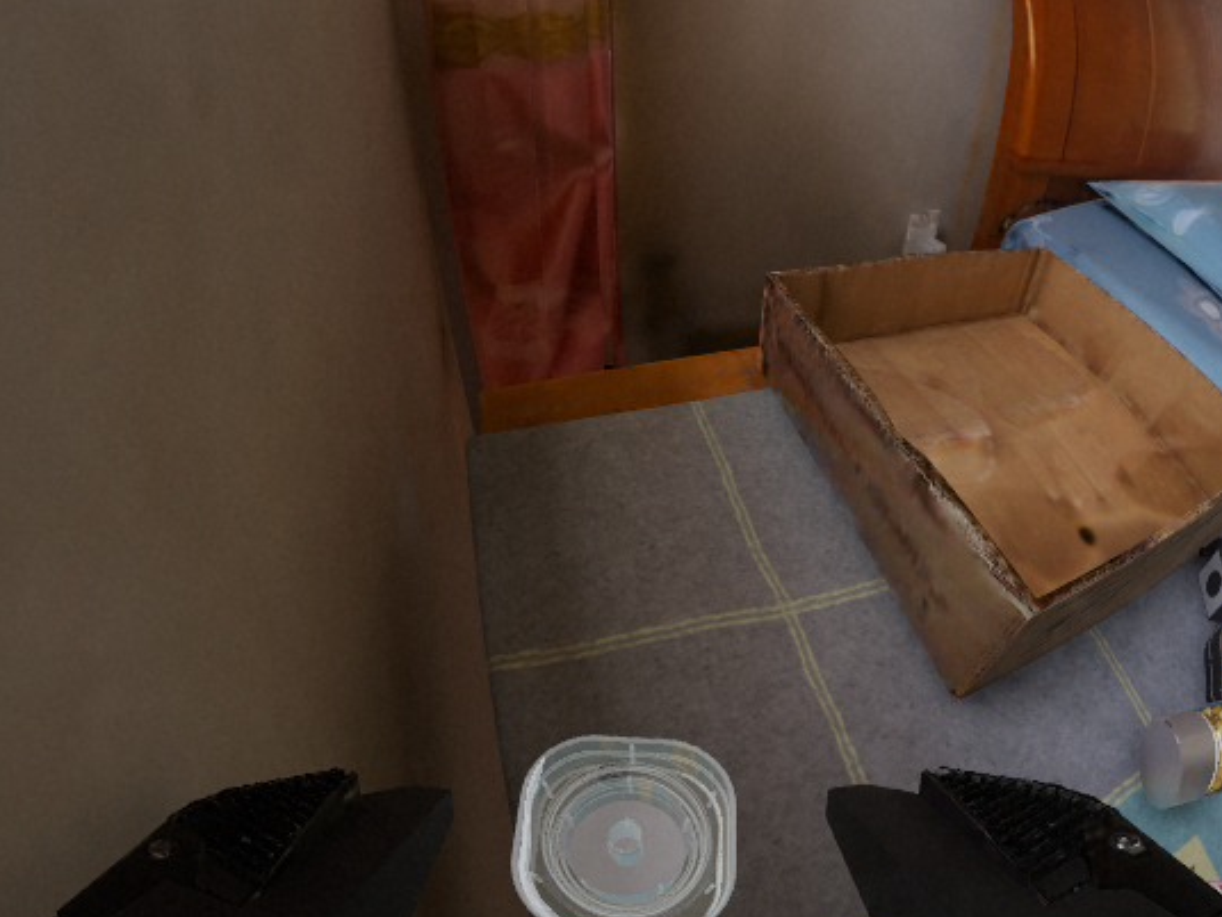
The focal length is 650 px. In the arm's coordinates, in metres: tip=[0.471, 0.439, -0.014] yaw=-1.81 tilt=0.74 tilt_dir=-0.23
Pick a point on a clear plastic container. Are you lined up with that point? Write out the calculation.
Clear plastic container: at (664, 813)
Spot straight below the gripper: (640, 820)
Error right in the image ≈ 0.009 m
Error up in the image ≈ 0.003 m
Image right, in the arm's axes = (cos(yaw), sin(yaw)) = (cos(-1.81), sin(-1.81)) = (-0.237, -0.972)
Image up, in the arm's axes = (-sin(yaw), cos(yaw)) = (0.972, -0.237)
Move = error right × image right + error up × image up = 0.009 × (-0.237, -0.972) + 0.003 × (0.972, -0.237) = (0.001, -0.009) m
New position = tip + move = (0.471, 0.439) + (0.001, -0.009) = (0.472, 0.430) m
Distance to move = √(0.001² + (-0.009)²) = 0.009 m
Lined up (within 0.02 m)? 0.009 < 0.02, so yes
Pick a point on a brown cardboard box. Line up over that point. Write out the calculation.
Brown cardboard box: at (1113, 459)
Spot straight below the gripper: (640, 820)
Error right in the image ≈ 0.297 m
Error up in the image ≈ 0.175 m
Image right, in the arm's axes = (cos(yaw), sin(yaw)) = (cos(-1.81), sin(-1.81)) = (-0.237, -0.972)
Image up, in the arm's axes = (-sin(yaw), cos(yaw)) = (0.972, -0.237)
Move = error right × image right + error up × image up = 0.297 × (-0.237, -0.972) + 0.175 × (0.972, -0.237) = (0.100, -0.330) m
New position = tip + move = (0.471, 0.439) + (0.100, -0.330) = (0.571, 0.109) m
Distance to move = √(0.100² + (-0.330)²) = 0.345 m
Already lined up (within 0.02 m)? 0.345 ≥ 0.02, so no
